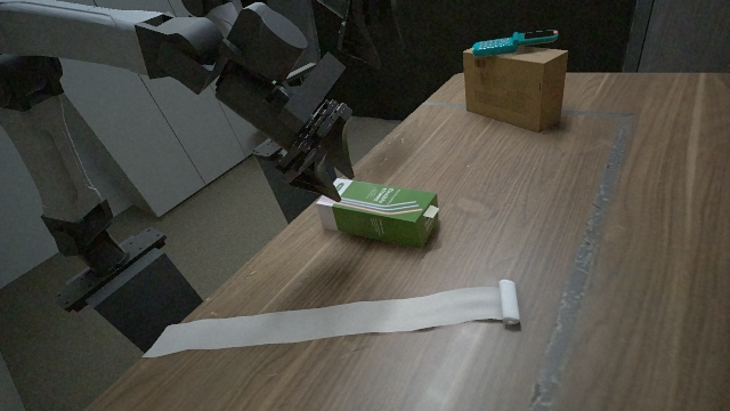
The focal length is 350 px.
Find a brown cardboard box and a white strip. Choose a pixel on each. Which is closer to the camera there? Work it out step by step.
Brown cardboard box: at (501, 91), depth: about 74.0 cm
White strip: at (295, 327), depth: about 47.5 cm
Compare the depths: 47.5 < 74.0
Closer: white strip
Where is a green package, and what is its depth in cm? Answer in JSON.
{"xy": [404, 220], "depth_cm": 51.1}
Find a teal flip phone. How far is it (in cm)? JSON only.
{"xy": [485, 51], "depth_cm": 70.7}
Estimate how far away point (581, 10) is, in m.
1.749
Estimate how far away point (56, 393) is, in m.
1.539
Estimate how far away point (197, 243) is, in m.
2.177
